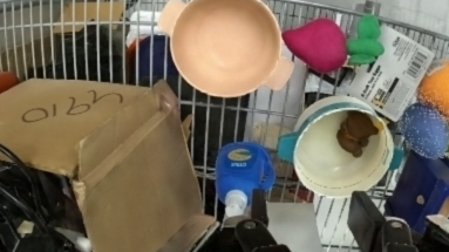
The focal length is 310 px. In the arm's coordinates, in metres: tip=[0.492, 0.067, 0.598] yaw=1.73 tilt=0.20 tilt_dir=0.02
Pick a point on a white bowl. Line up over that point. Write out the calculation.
White bowl: pixel (318, 176)
Going straight down, the gripper lands at: (277, 39)
Offset right in the image: about 0.054 m
Offset up in the image: about -0.126 m
Image right, in the arm's axes = (cos(yaw), sin(yaw)) = (cos(1.73), sin(1.73)) = (-0.159, 0.987)
Image up, in the arm's axes = (-sin(yaw), cos(yaw)) = (-0.987, -0.159)
Move = offset right * image right + offset up * image up = 0.054 * (-0.159, 0.987) + (-0.126) * (-0.987, -0.159) = (0.116, 0.073) m
New position = tip + move = (0.492, 0.067) + (0.116, 0.073) = (0.608, 0.140) m
Distance to move = sqrt(0.116^2 + 0.073^2) = 0.137 m
Already lined up (within 0.02 m)? 0.137 >= 0.02, so no
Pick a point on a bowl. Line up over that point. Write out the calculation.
Bowl: pixel (228, 60)
Going straight down, the gripper lands at: (277, 39)
Offset right in the image: about -0.074 m
Offset up in the image: about 0.027 m (measured in the arm's xy plane; from this camera angle, the point appears below the landing spot)
Image right, in the arm's axes = (cos(yaw), sin(yaw)) = (cos(1.73), sin(1.73)) = (-0.159, 0.987)
Image up, in the arm's axes = (-sin(yaw), cos(yaw)) = (-0.987, -0.159)
Move = offset right * image right + offset up * image up = -0.074 * (-0.159, 0.987) + 0.027 * (-0.987, -0.159) = (-0.015, -0.077) m
New position = tip + move = (0.492, 0.067) + (-0.015, -0.077) = (0.477, -0.010) m
Distance to move = sqrt((-0.015)^2 + (-0.077)^2) = 0.078 m
Already lined up (within 0.02 m)? 0.078 >= 0.02, so no
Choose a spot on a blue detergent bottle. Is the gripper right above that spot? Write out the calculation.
Blue detergent bottle: pixel (240, 167)
Going straight down, the gripper lands at: (277, 39)
Offset right in the image: about -0.051 m
Offset up in the image: about -0.084 m
Image right, in the arm's axes = (cos(yaw), sin(yaw)) = (cos(1.73), sin(1.73)) = (-0.159, 0.987)
Image up, in the arm's axes = (-sin(yaw), cos(yaw)) = (-0.987, -0.159)
Move = offset right * image right + offset up * image up = -0.051 * (-0.159, 0.987) + (-0.084) * (-0.987, -0.159) = (0.091, -0.037) m
New position = tip + move = (0.492, 0.067) + (0.091, -0.037) = (0.583, 0.030) m
Distance to move = sqrt(0.091^2 + (-0.037)^2) = 0.098 m
Lined up (within 0.02 m)? 0.098 >= 0.02, so no
